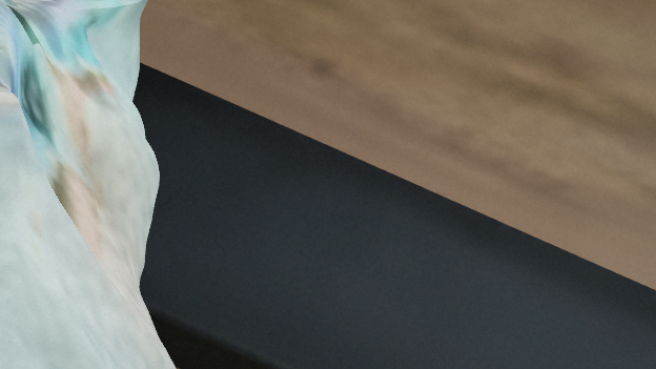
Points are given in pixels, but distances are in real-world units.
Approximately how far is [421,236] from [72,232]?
0.708 m

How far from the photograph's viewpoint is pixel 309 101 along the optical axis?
1542mm

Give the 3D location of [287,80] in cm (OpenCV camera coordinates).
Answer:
(-1.4, -3.5, 154.6)

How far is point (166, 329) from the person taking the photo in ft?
4.472

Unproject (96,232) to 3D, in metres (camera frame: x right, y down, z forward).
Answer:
(-0.036, 0.007, 0.708)

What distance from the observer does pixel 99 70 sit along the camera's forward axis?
0.723m

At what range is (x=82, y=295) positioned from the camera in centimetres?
68.1

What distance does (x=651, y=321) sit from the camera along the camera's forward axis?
1.374 meters

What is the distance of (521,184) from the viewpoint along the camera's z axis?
60.21 inches

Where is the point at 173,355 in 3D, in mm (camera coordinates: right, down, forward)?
(-46, 51, 1373)

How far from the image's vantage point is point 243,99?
60.64 inches

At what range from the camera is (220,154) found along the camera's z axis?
4.573 feet

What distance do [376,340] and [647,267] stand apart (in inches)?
7.02

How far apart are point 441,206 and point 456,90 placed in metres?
0.163

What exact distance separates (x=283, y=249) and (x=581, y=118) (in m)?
0.201

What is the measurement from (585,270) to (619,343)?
0.088ft

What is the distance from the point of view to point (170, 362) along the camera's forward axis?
28.03 inches
